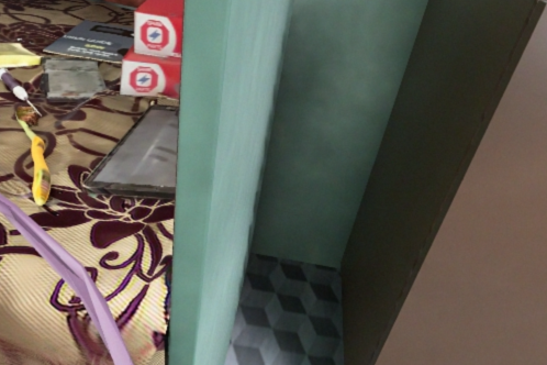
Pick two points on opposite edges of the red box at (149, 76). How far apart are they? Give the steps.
Physical size ~ 5.5 cm
Opposite edges: (149, 95), (151, 55)
Size in pixels = sqrt((151 - 149)**2 + (95 - 55)**2) = 40 px
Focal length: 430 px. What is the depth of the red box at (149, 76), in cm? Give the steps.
Distance = focal length * physical size / size in pixels = 430 * 5.5 / 40 = 59.1 cm
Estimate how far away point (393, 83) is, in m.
1.02
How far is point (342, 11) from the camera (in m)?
0.94
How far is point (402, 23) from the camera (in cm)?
95.1
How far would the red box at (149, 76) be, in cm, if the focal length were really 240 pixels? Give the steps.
Distance = focal length * physical size / size in pixels = 240 * 5.5 / 40 = 33.0 cm
